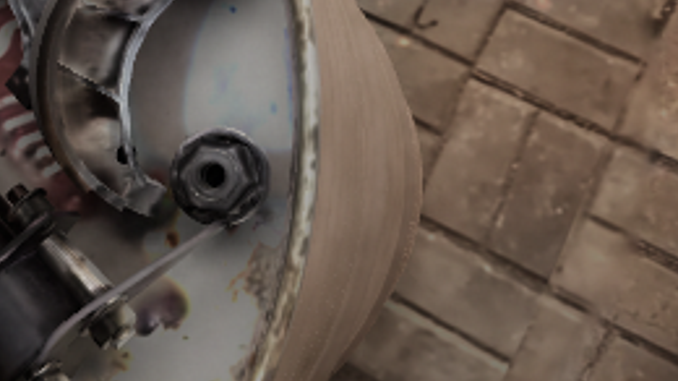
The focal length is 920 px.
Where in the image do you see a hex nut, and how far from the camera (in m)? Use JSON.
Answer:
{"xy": [235, 178], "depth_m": 0.330}

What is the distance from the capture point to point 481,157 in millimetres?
1204

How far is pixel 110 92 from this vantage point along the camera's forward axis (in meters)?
0.33

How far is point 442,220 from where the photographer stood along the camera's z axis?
3.979 ft

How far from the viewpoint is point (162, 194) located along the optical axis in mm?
347

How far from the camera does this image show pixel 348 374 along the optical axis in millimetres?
1234

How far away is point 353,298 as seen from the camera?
61.8cm

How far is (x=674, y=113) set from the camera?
3.838ft

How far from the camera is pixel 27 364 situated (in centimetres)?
31.2
